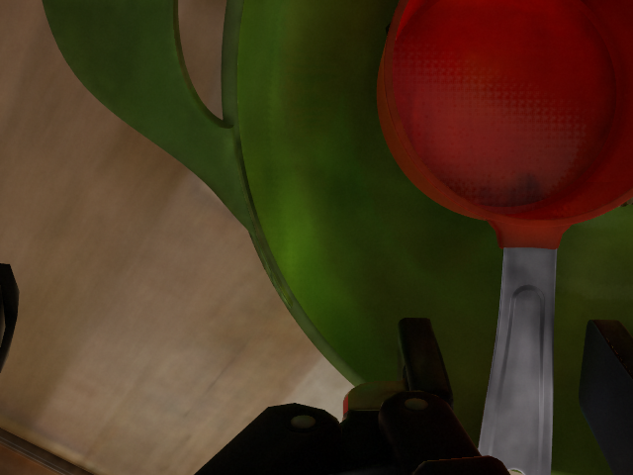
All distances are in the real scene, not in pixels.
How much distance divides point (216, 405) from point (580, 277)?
0.153m

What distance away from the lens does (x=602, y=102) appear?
207 mm

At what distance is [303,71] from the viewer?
0.192 meters

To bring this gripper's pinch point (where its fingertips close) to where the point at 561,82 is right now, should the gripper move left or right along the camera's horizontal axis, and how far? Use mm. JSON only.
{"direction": "right", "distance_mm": 25}

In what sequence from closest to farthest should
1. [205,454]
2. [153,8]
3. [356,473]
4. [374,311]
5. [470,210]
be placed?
[356,473] < [153,8] < [470,210] < [374,311] < [205,454]

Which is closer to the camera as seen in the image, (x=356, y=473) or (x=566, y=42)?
(x=356, y=473)

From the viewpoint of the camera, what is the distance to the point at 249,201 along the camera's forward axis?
15.9 centimetres

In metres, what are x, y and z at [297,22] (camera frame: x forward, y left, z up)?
(0.184, 0.005, 0.053)

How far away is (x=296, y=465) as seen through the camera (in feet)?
0.354

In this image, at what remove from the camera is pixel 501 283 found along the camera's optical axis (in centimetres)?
17.6

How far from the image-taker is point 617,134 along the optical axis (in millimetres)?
206

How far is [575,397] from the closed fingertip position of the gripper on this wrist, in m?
0.051

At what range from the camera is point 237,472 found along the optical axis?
0.104m

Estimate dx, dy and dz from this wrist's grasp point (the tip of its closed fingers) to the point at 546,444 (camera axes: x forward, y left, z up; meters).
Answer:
(0.013, -0.013, -0.023)

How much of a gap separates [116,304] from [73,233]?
0.032 m

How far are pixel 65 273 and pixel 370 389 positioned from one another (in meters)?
0.176

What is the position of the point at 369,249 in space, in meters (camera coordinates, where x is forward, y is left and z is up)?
(0.211, -0.015, -0.003)

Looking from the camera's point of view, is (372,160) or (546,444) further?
(372,160)

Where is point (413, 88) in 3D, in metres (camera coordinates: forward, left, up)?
(0.206, -0.027, 0.041)

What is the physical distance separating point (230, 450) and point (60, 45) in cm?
9.2

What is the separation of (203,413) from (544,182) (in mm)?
172

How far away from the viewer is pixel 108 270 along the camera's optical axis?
0.910 feet

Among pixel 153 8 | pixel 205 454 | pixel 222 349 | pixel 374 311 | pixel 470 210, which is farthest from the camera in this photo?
pixel 205 454

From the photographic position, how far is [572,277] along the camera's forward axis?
9.07 inches

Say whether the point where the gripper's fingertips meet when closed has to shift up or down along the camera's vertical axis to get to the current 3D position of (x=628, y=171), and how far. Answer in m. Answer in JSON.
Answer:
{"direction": "up", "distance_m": 0.044}

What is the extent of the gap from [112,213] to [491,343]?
13.8cm

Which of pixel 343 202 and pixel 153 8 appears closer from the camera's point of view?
pixel 153 8
